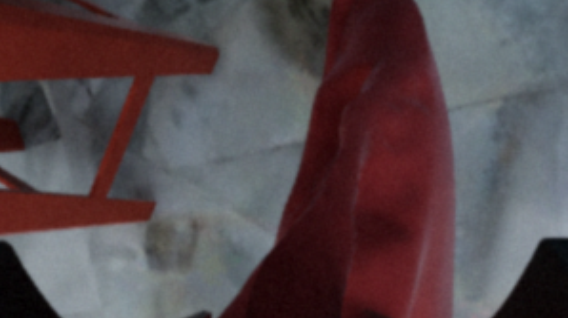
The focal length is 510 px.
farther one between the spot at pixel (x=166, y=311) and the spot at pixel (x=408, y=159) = spot at pixel (x=166, y=311)
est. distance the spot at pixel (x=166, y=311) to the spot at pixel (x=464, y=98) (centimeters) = 58.6
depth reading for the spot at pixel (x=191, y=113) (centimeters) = 83.4
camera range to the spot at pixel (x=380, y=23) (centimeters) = 39.5
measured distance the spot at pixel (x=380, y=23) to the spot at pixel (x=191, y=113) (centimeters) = 49.3
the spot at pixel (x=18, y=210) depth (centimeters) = 60.3
